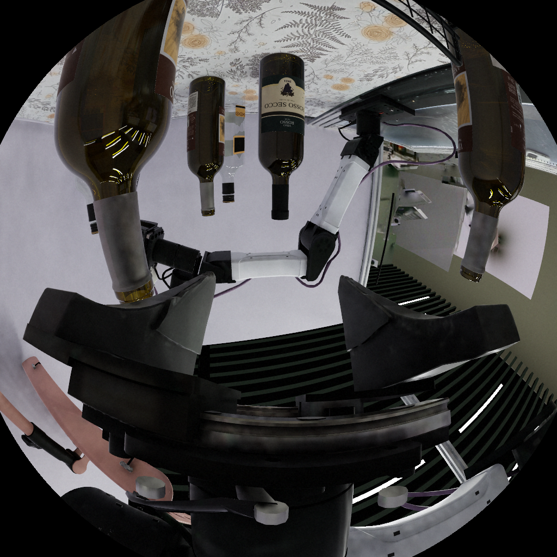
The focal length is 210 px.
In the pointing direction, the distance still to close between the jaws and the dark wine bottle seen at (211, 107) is 33 cm.
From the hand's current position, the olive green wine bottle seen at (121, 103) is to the left.
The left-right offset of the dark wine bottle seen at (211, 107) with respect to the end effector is 13 cm to the left.
